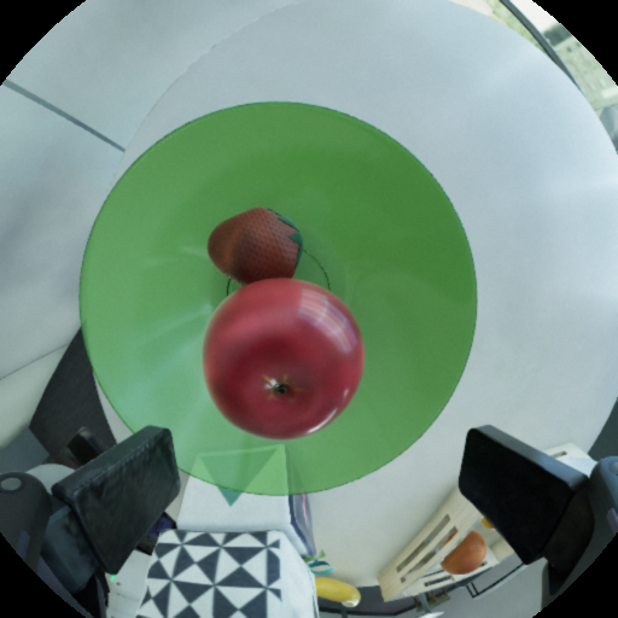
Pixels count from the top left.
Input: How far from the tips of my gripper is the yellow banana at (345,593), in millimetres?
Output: 409 millimetres from the fingertips.
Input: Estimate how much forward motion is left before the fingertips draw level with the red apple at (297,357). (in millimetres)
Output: Roughly 19 millimetres.
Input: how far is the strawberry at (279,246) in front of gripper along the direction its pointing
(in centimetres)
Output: Roughly 4.6 centimetres.
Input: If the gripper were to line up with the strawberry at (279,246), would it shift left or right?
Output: For the strawberry at (279,246), it's left.
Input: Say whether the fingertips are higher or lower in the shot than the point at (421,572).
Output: The fingertips are higher in the shot.
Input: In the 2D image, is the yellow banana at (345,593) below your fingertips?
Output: Yes.
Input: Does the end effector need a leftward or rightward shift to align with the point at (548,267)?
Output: That's right.
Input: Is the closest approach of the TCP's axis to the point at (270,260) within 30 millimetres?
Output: No.
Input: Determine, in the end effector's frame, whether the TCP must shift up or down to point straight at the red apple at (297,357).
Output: Move the gripper up.
